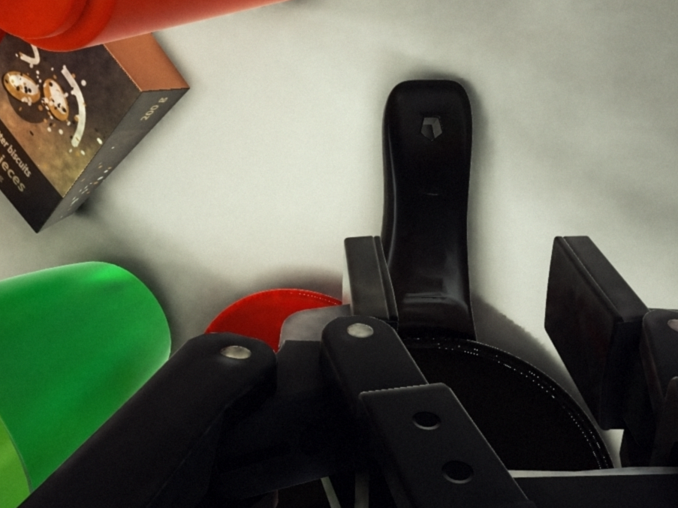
(1) Which has more distance from the camera: pixel (287,395) or pixel (352,144)?
Solution: pixel (352,144)
(2) Need the closer of pixel (354,399) and pixel (263,316) to the camera.
Solution: pixel (354,399)
(3) Estimate the distance between the camera and pixel (487,278). Report lengths in meters.
Solution: 0.237 m
(4) Is pixel (636,378) nearer the camera than pixel (125,451), or is it the reverse?
Solution: pixel (125,451)
(5) Pixel (263,316) is how far from pixel (125,451) (meters)?
Solution: 0.169 m
(6) Q: distance between pixel (354,399) and pixel (352,144) (meters)?
Solution: 0.141 m
